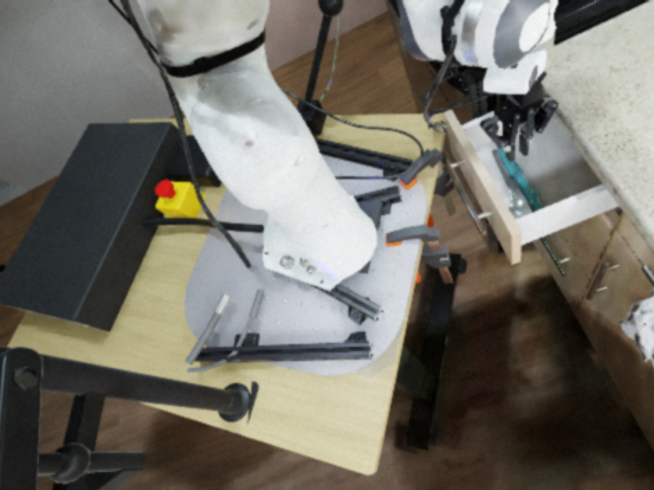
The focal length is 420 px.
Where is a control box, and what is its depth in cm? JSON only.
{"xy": [88, 282], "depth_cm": 82.9}
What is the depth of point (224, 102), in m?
0.409
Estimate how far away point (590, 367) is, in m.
1.298
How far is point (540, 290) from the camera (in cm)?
143.8
